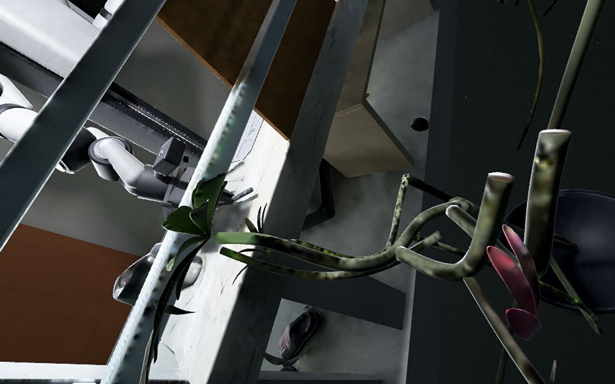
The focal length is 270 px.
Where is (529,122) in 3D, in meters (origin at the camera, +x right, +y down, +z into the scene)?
(0.722, -0.228, 0.870)

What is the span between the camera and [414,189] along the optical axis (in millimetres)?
917

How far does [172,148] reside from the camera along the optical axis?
372 millimetres

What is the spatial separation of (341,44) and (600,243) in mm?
675

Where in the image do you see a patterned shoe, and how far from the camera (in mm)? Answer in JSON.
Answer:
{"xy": [304, 329], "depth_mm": 930}

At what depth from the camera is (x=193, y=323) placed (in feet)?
1.39

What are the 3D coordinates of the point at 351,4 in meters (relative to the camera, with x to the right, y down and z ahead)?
(0.104, -0.444, 0.640)

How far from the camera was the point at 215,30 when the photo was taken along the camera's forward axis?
0.37 metres

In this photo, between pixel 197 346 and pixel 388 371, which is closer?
pixel 197 346

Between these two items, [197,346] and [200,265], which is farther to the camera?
[200,265]

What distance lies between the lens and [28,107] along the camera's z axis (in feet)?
1.70

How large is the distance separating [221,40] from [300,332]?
2.956 feet

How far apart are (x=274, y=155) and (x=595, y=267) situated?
666 millimetres

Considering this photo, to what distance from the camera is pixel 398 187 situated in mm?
961

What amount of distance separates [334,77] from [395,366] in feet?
2.45

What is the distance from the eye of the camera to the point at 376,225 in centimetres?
95.3

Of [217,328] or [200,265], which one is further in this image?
[200,265]

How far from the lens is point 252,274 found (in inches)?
15.83
